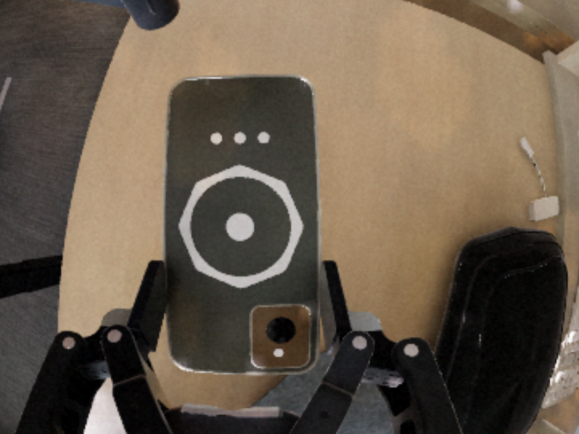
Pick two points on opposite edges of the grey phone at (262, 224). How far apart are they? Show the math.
Real size: about 7.3 cm
Opposite edges: (162, 224), (321, 224)
Size in pixels = 321 - 162 = 159 px
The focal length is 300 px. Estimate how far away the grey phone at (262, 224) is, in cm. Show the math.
Depth = focal length * real size / size in pixels = 300 * 7.3 / 159 = 13.8 cm
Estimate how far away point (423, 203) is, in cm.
24.8
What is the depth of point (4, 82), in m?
1.08
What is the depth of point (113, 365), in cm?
7.7
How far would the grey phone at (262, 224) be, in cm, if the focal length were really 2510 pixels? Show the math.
Depth = focal length * real size / size in pixels = 2510 * 7.3 / 159 = 115.2 cm
